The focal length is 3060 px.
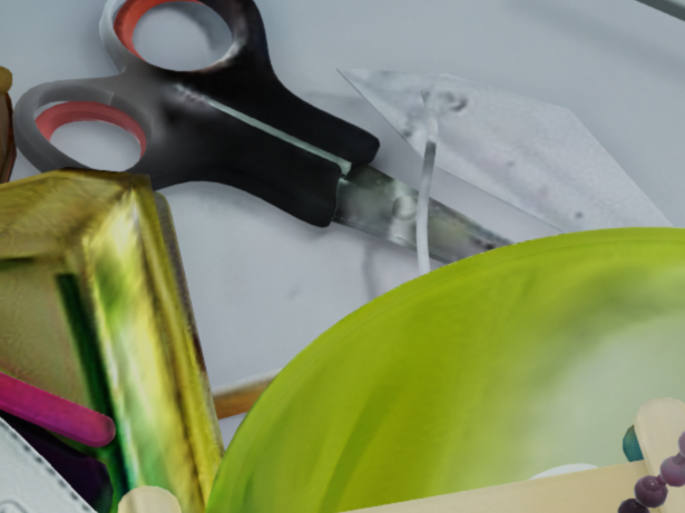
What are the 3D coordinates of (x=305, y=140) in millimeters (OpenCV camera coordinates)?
(-8, -26, 691)

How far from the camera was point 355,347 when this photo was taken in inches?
21.45

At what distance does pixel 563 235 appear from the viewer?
55.5cm

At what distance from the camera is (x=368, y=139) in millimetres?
691

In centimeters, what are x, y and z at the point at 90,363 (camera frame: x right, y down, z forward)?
(-5.3, 2.2, 64.1)

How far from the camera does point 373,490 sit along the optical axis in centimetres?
57.3

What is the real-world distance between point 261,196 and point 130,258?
0.053 metres

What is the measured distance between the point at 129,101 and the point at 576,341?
0.554ft

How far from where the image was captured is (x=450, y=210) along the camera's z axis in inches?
26.91

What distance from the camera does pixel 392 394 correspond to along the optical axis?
0.560 m

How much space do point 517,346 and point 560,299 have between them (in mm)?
13

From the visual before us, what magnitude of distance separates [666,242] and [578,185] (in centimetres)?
13.6

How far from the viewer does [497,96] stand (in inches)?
27.77

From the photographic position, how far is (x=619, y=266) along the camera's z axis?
556 mm

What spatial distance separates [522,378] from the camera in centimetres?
57.4

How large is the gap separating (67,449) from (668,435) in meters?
0.158

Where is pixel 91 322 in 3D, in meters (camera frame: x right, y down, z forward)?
(-0.053, 0.014, 0.649)
